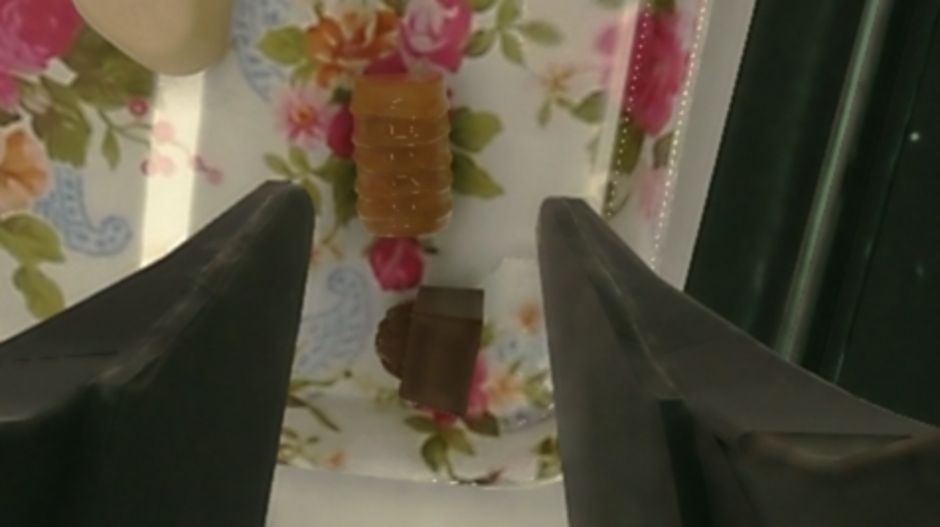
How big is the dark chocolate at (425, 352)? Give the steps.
Actual size ≈ 2.5 cm
Edge pixels: (415, 404), (438, 286)
Size in the image = √((438 - 415)² + (404 - 286)²) = 120 px
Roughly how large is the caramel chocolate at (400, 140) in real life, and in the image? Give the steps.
Actual size ≈ 3.3 cm
Edge pixels: (398, 73), (405, 236)
Size in the image = √((405 - 398)² + (236 - 73)²) = 163 px
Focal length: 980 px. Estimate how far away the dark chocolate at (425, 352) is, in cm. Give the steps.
Distance from the camera = focal length · actual size / size in the image = 980 · 2.5 / 120 = 20.4 cm
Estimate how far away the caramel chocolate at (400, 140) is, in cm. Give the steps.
Distance from the camera = focal length · actual size / size in the image = 980 · 3.3 / 163 = 19.8 cm
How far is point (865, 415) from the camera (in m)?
0.07
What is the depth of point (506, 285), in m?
0.21
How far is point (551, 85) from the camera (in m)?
0.20
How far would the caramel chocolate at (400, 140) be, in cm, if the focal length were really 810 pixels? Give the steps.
Distance from the camera = focal length · actual size / size in the image = 810 · 3.3 / 163 = 16.4 cm
